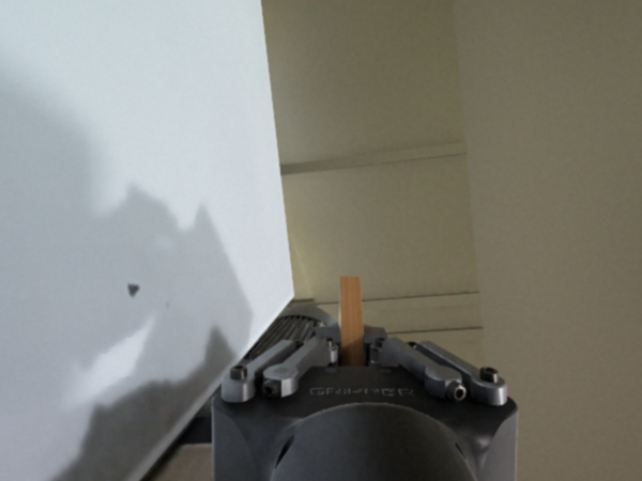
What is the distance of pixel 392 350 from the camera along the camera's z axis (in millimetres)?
142

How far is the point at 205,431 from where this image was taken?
21.3 cm

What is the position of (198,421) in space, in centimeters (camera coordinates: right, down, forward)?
(-7.6, 11.3, 22.4)

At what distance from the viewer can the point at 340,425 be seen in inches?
3.04

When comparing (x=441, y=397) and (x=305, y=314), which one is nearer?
(x=441, y=397)

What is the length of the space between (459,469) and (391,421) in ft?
0.049

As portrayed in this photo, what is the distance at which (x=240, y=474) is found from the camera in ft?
0.327

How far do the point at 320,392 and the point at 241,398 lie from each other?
2.5 cm

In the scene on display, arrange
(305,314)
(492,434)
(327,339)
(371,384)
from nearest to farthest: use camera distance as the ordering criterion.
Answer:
(492,434), (371,384), (327,339), (305,314)

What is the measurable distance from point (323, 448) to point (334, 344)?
0.088 metres

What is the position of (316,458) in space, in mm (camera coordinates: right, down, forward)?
(-1, 43, 70)

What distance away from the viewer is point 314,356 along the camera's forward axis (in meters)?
0.136

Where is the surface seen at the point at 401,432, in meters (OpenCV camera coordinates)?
(0.016, 0.040, 0.074)

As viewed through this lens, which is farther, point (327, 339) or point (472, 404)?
point (327, 339)

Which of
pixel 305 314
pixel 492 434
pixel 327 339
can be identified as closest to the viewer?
pixel 492 434

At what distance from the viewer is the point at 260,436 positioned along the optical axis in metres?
0.097

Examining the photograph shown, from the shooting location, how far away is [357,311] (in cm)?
18.8

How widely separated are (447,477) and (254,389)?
0.212 ft

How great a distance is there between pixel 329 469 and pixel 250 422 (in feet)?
0.137

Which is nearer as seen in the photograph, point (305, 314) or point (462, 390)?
point (462, 390)

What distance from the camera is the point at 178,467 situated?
183 mm

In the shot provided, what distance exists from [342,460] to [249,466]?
4.3 cm

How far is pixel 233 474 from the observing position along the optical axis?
0.334ft
